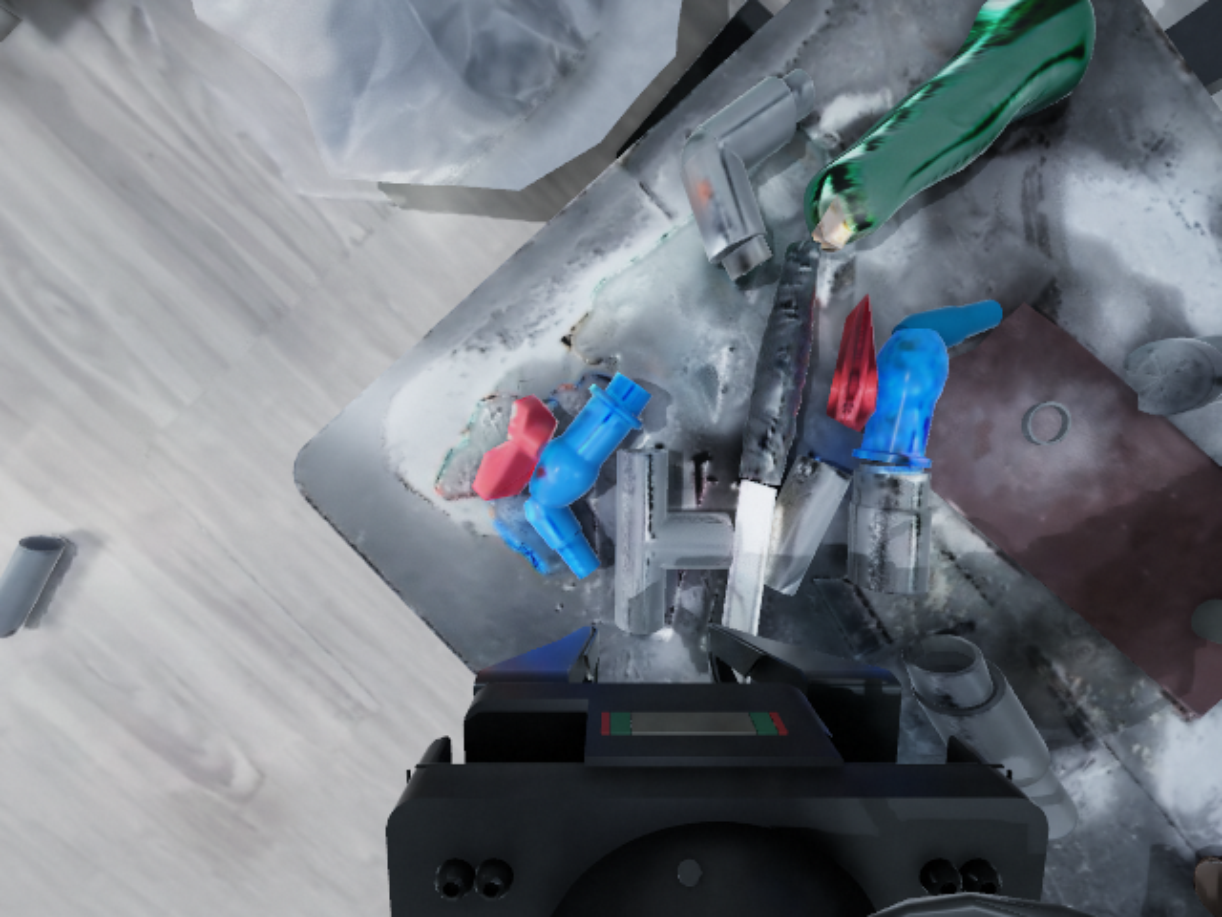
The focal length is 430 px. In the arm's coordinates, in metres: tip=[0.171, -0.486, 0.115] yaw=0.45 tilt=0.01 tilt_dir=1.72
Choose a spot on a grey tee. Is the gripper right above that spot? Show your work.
Grey tee: pixel (673, 537)
Where the gripper would land: (646, 611)
Gap right in the picture ≈ 0.012 m
Gap up in the picture ≈ 0.035 m
Picture right, in the arm's axes = (cos(yaw), sin(yaw)) = (cos(0.45), sin(0.45)) = (0.900, 0.435)
Picture up, in the arm's axes = (-sin(yaw), cos(yaw)) = (-0.435, 0.900)
Move = gap right × picture right + gap up × picture up = 0.012 × (0.900, 0.435) + 0.035 × (-0.435, 0.900) = (-0.004, 0.037) m
Target = tip + move = (0.171, -0.486) + (-0.004, 0.037) = (0.167, -0.449) m
Length of the move = √((-0.004)² + 0.037²) = 0.037 m
Lined up (within 0.02 m)? 0.037 ≥ 0.02, so no
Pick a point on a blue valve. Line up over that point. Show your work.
Blue valve: pixel (606, 415)
Where the gripper would land: (646, 611)
Gap right in the picture ≈ -0.019 m
Gap up in the picture ≈ 0.090 m
Picture right, in the arm's axes = (cos(yaw), sin(yaw)) = (cos(0.45), sin(0.45)) = (0.900, 0.435)
Picture up, in the arm's axes = (-sin(yaw), cos(yaw)) = (-0.435, 0.900)
Move = gap right × picture right + gap up × picture up = -0.019 × (0.900, 0.435) + 0.090 × (-0.435, 0.900) = (-0.056, 0.073) m
Target = tip + move = (0.171, -0.486) + (-0.056, 0.073) = (0.115, -0.413) m
Length of the move = √((-0.056)² + 0.073²) = 0.092 m
Already lined up (within 0.02 m)? 0.092 ≥ 0.02, so no
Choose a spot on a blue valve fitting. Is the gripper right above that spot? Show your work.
Blue valve fitting: pixel (915, 375)
Where the gripper would land: (646, 611)
Gap right in the picture ≈ 0.113 m
Gap up in the picture ≈ 0.107 m
Picture right, in the arm's axes = (cos(yaw), sin(yaw)) = (cos(0.45), sin(0.45)) = (0.900, 0.435)
Picture up, in the arm's axes = (-sin(yaw), cos(yaw)) = (-0.435, 0.900)
Move = gap right × picture right + gap up × picture up = 0.113 × (0.900, 0.435) + 0.107 × (-0.435, 0.900) = (0.055, 0.145) m
Target = tip + move = (0.171, -0.486) + (0.055, 0.145) = (0.226, -0.341) m
Length of the move = √(0.055² + 0.145²) = 0.155 m
Lined up (within 0.02 m)? 0.155 ≥ 0.02, so no
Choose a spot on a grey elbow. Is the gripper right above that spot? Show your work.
Grey elbow: pixel (737, 235)
Where the gripper would land: (646, 611)
Gap right in the picture ≈ 0.037 m
Gap up in the picture ≈ 0.166 m
Picture right, in the arm's axes = (cos(yaw), sin(yaw)) = (cos(0.45), sin(0.45)) = (0.900, 0.435)
Picture up, in the arm's axes = (-sin(yaw), cos(yaw)) = (-0.435, 0.900)
Move = gap right × picture right + gap up × picture up = 0.037 × (0.900, 0.435) + 0.166 × (-0.435, 0.900) = (-0.039, 0.165) m
Target = tip + move = (0.171, -0.486) + (-0.039, 0.165) = (0.132, -0.321) m
Length of the move = √((-0.039)² + 0.165²) = 0.170 m
Lined up (within 0.02 m)? 0.170 ≥ 0.02, so no
